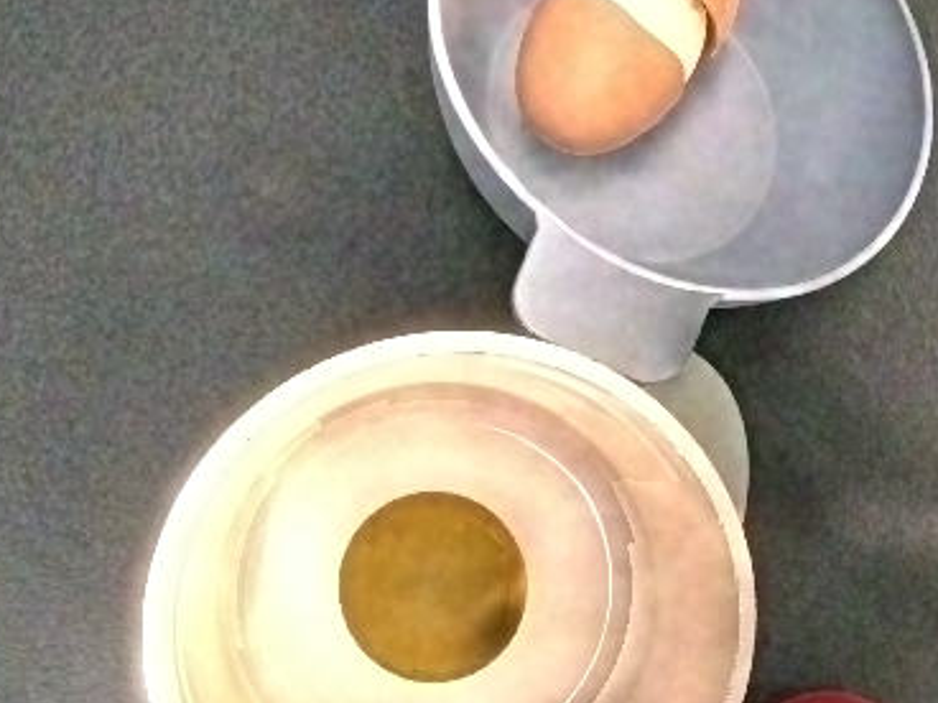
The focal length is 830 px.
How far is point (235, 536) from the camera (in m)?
0.19
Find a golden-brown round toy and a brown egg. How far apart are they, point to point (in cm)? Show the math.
Golden-brown round toy: at (447, 576), depth ≈ 15.7 cm
Brown egg: at (597, 59), depth ≈ 16.9 cm
Offset in the image plane ≈ 11.3 cm
Depth offset = 16.9 − 15.7 = 1.2 cm
Distance = √(offset in the image plane² + depth offset²) = √(11.3² + 1.2²) = 11.4 cm
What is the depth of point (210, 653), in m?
0.18
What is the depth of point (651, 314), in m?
0.15
